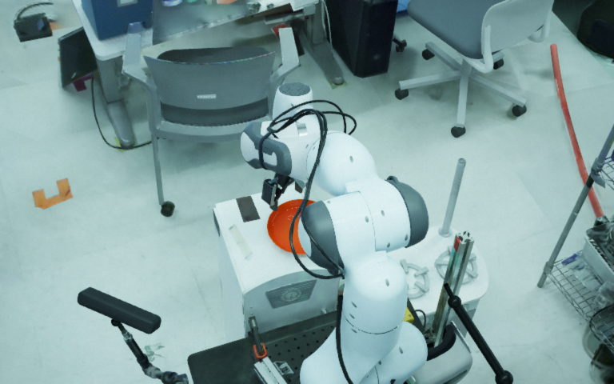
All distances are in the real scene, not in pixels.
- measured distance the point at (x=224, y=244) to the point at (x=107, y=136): 5.2 ft
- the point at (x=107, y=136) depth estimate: 10.8 ft
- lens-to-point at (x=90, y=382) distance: 8.3 ft
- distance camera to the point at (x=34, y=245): 9.5 ft
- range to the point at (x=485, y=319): 9.0 ft
